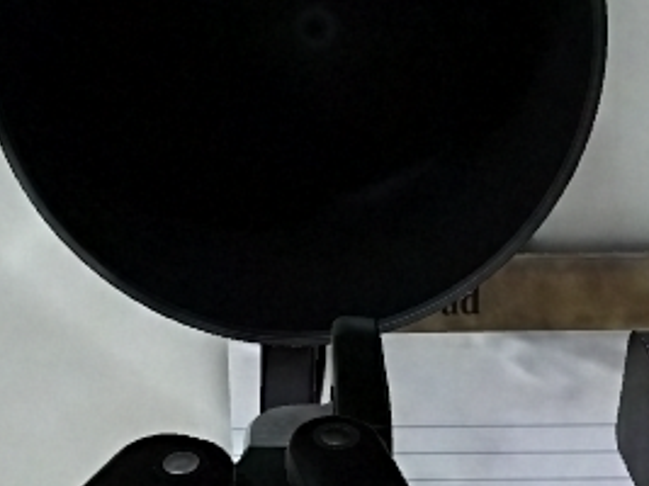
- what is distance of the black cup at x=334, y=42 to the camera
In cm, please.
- 28.3 cm.
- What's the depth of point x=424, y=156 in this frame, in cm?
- 28.8 cm.
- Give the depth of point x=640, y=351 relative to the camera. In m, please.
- 0.161 m.
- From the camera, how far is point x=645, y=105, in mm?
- 285 mm.
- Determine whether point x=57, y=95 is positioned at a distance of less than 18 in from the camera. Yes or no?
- Yes.
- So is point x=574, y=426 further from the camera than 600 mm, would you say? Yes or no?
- No.
